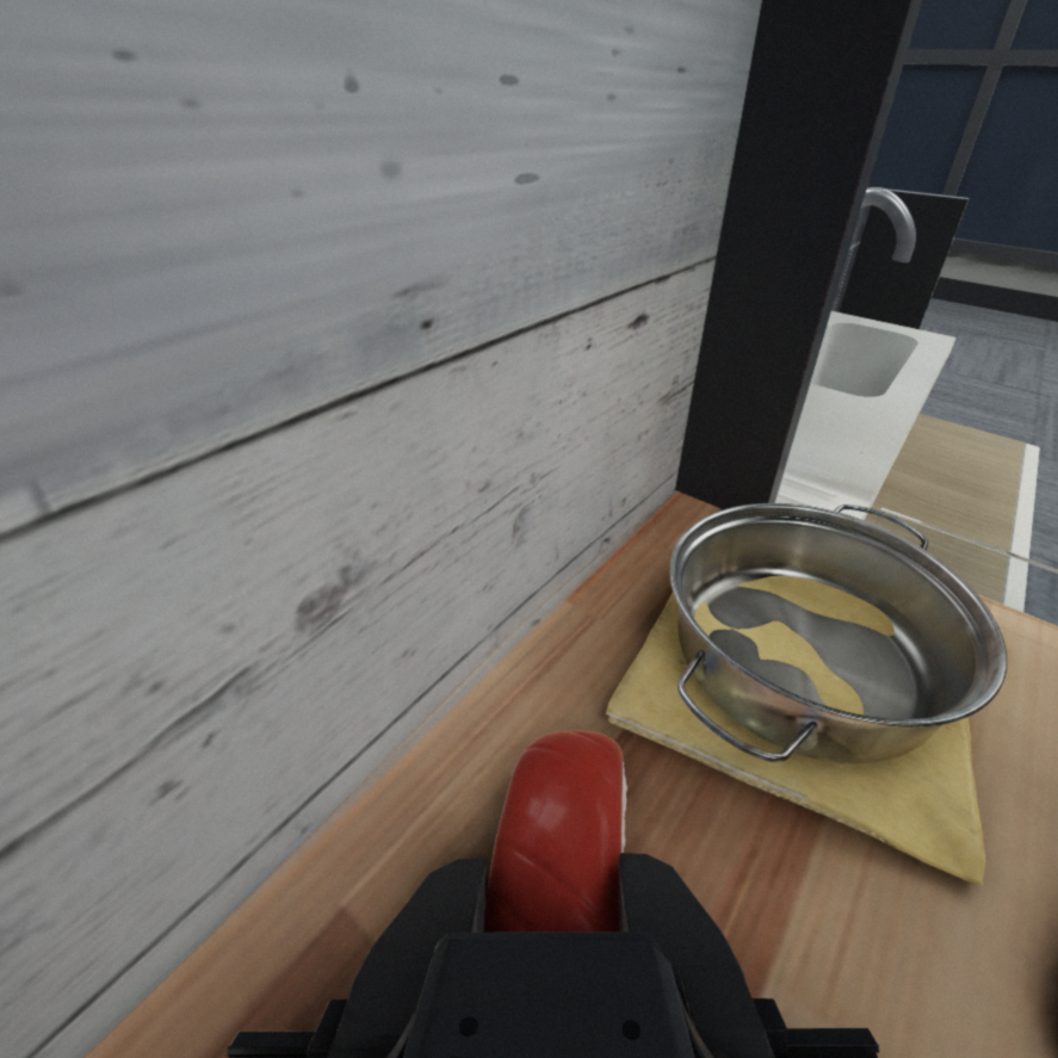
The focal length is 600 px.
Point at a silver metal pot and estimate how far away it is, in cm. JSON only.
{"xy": [914, 698], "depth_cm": 19.4}
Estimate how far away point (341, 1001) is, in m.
0.096
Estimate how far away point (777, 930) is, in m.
0.147
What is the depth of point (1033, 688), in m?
0.211
